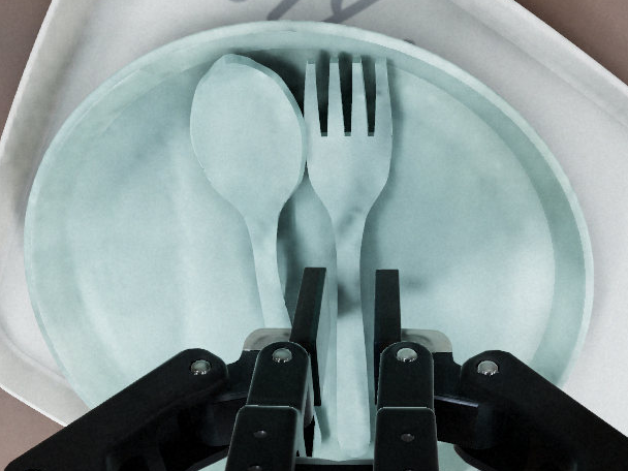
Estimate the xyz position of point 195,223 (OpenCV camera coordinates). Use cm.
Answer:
(-3.8, -0.3, 19.0)

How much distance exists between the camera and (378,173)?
0.172 m

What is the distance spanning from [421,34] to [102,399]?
0.555ft

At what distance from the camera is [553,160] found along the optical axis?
148 millimetres

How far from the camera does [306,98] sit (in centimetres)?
16.0

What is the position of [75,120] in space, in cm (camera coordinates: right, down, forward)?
(-6.7, -3.1, 15.6)

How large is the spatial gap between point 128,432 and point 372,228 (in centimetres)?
9.9

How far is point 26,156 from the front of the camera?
0.603 feet

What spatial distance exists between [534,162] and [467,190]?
25 millimetres

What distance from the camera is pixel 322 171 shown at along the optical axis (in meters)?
0.174

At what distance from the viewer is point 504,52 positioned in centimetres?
15.8

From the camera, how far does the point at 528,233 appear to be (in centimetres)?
17.7

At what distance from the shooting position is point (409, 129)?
169 mm
